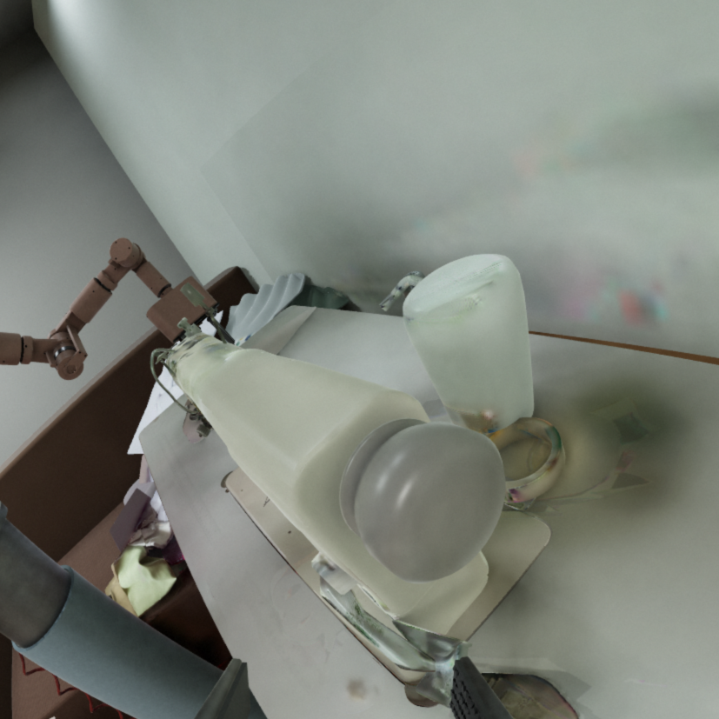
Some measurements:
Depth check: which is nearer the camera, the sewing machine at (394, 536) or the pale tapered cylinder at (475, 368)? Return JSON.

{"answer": "sewing machine"}

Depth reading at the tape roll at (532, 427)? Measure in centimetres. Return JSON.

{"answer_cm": 43.9}

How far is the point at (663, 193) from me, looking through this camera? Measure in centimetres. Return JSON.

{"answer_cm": 50.2}

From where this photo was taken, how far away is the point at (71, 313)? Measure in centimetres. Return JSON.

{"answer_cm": 94.1}

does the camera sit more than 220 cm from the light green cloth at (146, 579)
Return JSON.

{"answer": false}

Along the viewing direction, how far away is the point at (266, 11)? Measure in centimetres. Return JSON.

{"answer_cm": 76.1}

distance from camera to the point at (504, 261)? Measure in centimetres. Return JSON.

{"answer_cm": 40.2}

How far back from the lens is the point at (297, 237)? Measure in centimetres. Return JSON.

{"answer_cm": 140.5}

